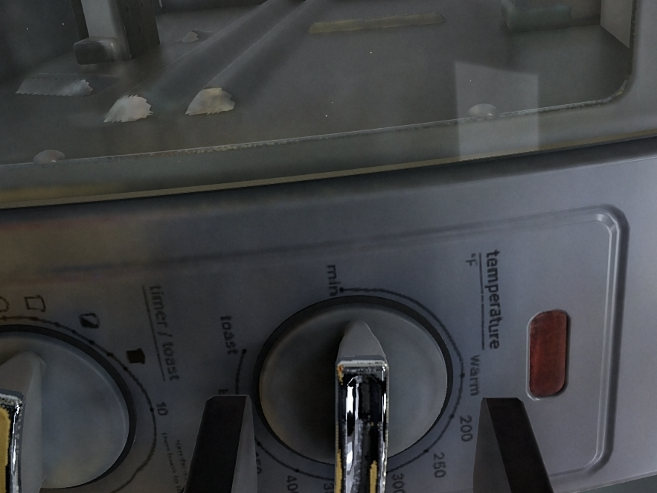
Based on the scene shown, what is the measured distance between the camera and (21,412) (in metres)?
0.125

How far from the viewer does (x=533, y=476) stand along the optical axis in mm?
104

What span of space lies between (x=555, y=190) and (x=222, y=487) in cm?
7.5

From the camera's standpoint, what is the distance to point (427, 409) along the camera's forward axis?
5.68 inches

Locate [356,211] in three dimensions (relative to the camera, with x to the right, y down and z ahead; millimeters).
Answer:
(5, -6, 130)

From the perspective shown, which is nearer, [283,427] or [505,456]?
[505,456]

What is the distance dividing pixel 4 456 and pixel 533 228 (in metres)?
0.098

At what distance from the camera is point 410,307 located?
0.138 metres

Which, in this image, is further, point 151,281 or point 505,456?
point 151,281

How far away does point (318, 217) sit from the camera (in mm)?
130

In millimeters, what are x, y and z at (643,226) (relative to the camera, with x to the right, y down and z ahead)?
(58, -4, 138)

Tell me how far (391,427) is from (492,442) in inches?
1.33

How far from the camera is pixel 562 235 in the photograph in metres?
0.136

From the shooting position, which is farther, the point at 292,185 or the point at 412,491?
the point at 412,491

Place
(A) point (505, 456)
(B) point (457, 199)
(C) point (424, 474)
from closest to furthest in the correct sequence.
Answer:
1. (A) point (505, 456)
2. (B) point (457, 199)
3. (C) point (424, 474)

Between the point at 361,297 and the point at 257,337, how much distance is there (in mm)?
21

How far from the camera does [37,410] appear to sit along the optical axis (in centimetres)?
14.0

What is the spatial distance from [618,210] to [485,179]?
27 millimetres

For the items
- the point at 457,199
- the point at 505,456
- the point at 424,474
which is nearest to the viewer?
the point at 505,456

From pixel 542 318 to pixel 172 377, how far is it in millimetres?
71

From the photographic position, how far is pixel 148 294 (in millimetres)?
135

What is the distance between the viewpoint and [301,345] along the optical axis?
13.7cm

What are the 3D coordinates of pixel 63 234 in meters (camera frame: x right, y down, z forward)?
(-0.045, -0.002, 0.131)
